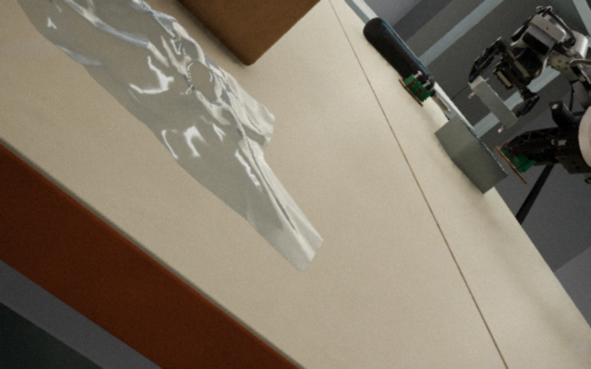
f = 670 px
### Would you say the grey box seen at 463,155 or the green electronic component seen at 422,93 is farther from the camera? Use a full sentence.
Of the grey box seen at 463,155 and the green electronic component seen at 422,93, the more distant from the viewpoint is the green electronic component.

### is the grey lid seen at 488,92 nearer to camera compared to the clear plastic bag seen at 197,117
no

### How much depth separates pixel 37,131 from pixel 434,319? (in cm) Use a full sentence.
Along the optical axis, pixel 434,319 is offset behind pixel 37,131 by 14.3 cm.

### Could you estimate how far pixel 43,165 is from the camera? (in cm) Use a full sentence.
Pixel 43,165 is at a depth of 13.5 cm.

